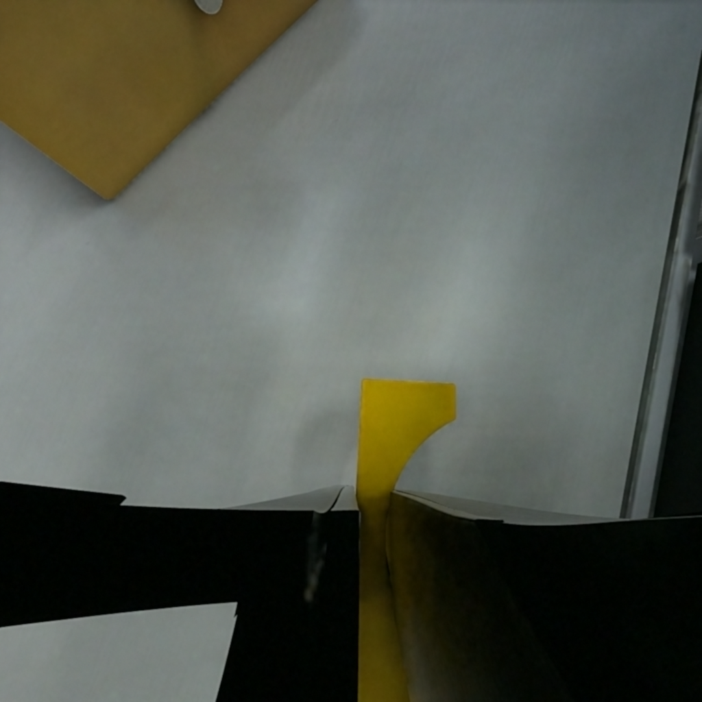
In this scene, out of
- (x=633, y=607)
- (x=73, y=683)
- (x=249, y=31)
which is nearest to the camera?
(x=633, y=607)

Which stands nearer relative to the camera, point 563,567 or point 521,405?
point 563,567

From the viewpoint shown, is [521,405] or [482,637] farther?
[521,405]

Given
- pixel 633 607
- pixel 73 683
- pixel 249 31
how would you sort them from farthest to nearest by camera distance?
pixel 249 31, pixel 73 683, pixel 633 607

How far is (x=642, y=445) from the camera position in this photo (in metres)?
0.12

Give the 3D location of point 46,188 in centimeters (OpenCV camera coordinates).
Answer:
(-16.1, -8.5, 12.8)

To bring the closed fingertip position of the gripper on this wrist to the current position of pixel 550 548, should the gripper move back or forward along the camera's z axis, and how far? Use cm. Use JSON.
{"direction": "back", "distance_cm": 5.8}

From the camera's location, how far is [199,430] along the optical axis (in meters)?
0.11

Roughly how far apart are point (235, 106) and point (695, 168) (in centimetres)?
25.6

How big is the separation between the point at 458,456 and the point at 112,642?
17.1 centimetres

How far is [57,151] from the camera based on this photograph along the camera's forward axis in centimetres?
10.1

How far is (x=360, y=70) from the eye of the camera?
0.443 feet

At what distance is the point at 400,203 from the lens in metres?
0.13

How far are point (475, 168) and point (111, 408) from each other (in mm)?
219

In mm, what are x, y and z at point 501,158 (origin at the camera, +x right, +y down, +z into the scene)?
(80, -103, 129)

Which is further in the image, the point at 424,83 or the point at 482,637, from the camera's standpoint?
the point at 424,83

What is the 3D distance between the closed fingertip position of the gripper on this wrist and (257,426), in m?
0.06

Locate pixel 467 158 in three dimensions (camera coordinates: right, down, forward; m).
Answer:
(0.062, -0.103, 0.129)

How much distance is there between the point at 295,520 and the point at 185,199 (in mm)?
158

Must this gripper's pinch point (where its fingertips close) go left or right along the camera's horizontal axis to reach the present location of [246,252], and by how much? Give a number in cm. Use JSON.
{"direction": "left", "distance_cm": 5.9}

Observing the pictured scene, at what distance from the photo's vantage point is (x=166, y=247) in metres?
0.12

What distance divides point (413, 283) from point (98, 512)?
0.409ft

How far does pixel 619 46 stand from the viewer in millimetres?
136

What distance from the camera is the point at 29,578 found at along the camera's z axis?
0.01 meters

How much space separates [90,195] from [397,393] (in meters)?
0.19

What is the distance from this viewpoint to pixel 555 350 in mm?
117

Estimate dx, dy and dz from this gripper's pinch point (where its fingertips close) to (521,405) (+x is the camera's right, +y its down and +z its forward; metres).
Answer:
(0.075, -0.013, 0.039)
